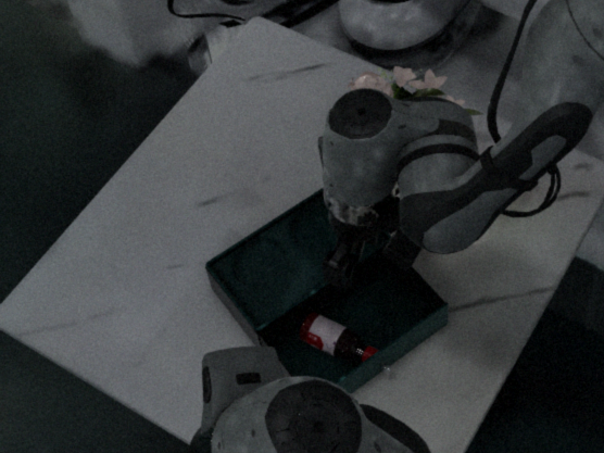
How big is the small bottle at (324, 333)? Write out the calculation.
Real size ≈ 9.6 cm
Opposite edges: (303, 323), (363, 353)
Size in pixels = √((363 - 303)² + (353 - 323)²) = 67 px
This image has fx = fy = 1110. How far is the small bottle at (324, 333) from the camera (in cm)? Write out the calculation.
Distance from the camera = focal length × real size / size in pixels = 1110 × 9.6 / 67 = 159.0 cm
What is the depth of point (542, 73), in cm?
111.9
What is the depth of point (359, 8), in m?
2.382
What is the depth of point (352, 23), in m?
2.400
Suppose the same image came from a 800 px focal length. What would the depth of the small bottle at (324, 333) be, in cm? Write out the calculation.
Distance from the camera = focal length × real size / size in pixels = 800 × 9.6 / 67 = 114.6 cm
